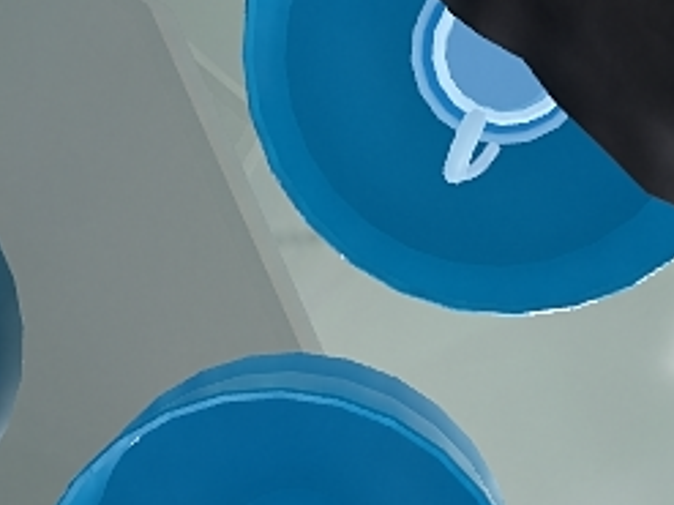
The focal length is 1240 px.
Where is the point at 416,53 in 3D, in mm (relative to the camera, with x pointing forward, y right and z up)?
(140, 9, 23)

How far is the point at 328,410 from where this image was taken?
15.9 cm

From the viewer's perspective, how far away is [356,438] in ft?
0.522

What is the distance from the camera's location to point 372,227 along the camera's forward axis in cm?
15.3

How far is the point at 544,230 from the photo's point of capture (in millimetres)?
154

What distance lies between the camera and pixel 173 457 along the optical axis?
16.1 centimetres

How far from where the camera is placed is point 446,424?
15.2 centimetres

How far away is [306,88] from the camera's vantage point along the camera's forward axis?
15.4 centimetres

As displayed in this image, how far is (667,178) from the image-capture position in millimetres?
106

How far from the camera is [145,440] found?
16.1 cm
